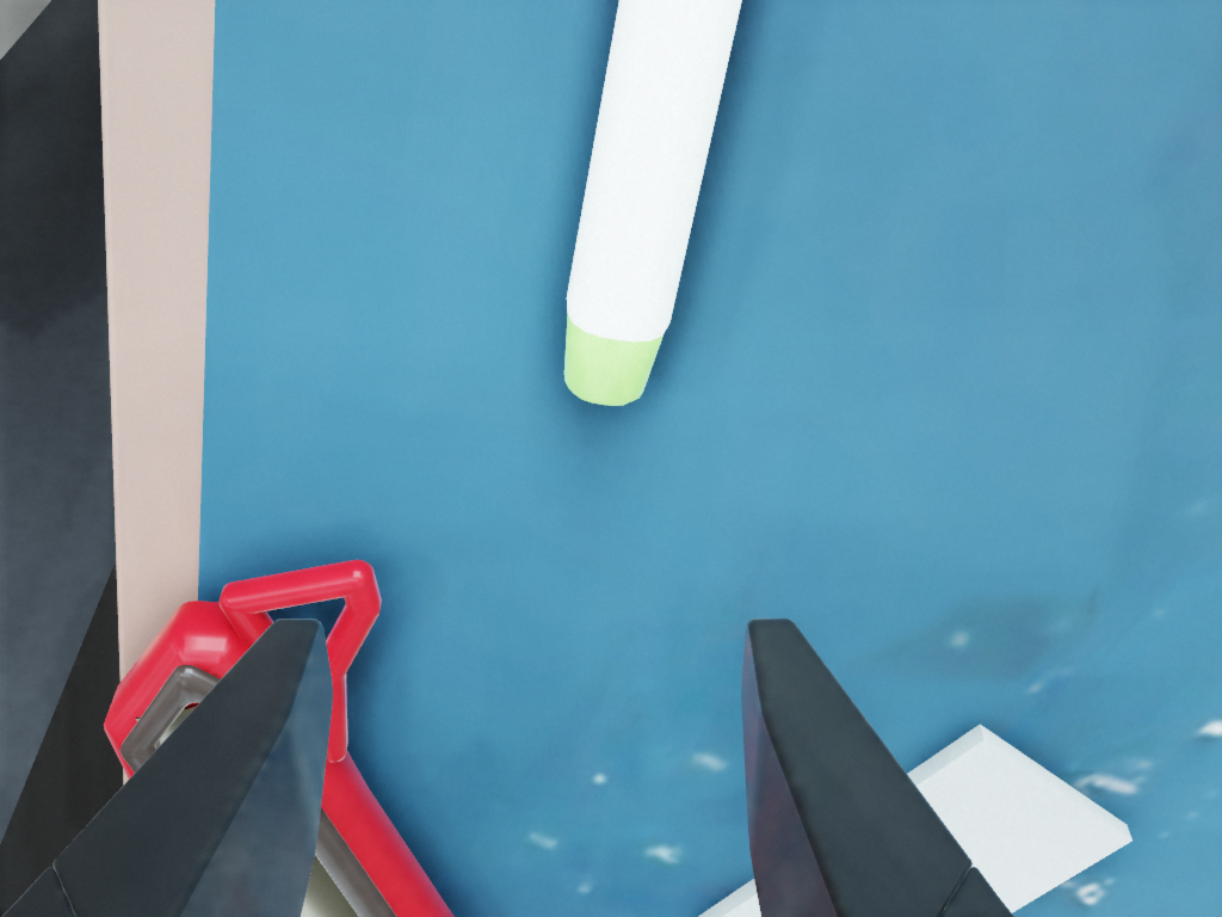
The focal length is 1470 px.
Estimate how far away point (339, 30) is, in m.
0.149
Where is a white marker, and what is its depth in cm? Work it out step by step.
Pixel: (633, 289)
Endpoints: (587, 184), (695, 208)
Span in the image = √((695 - 587)² + (208 - 184)²) = 111 px
Actual span ≈ 1.1 cm
Distance from the camera = focal length × actual span / span in the image = 1470 × 1.1 / 111 = 14.6 cm
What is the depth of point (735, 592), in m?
0.195
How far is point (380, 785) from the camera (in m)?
0.218
